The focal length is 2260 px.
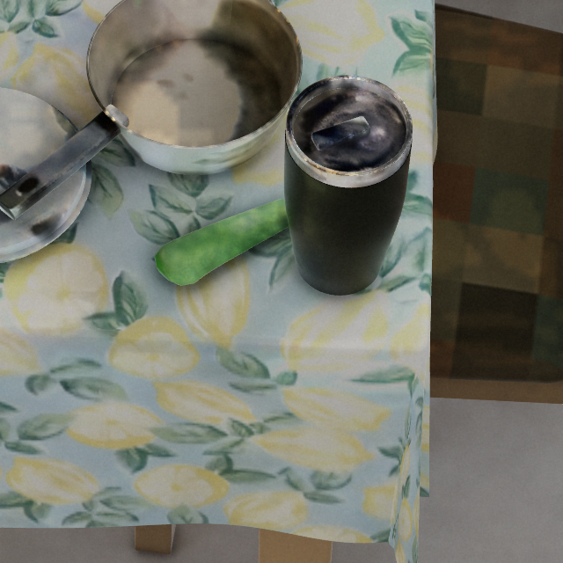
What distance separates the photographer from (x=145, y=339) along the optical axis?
1.650 m

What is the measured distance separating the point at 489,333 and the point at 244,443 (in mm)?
323

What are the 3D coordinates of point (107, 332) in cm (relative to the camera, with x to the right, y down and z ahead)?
(-12.7, 3.8, 164.9)

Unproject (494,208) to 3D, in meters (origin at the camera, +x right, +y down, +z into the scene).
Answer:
(0.196, -0.067, 2.071)

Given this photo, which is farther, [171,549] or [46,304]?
[171,549]

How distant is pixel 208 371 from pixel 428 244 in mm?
191

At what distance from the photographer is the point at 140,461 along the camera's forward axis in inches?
71.24

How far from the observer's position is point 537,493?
2.434m

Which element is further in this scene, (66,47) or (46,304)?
(66,47)

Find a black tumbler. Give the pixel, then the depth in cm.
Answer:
[338,184], 152.5 cm

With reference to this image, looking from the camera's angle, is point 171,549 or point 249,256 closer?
point 249,256

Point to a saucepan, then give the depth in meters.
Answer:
(155, 97), 1.760 meters

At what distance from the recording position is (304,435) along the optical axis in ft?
5.764

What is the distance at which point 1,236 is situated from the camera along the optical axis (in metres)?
1.663

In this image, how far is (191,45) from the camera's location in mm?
1787

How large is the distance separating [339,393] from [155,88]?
283 millimetres

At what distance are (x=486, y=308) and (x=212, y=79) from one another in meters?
0.389

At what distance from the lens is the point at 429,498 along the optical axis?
2428 mm

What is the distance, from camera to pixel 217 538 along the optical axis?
7.865 ft
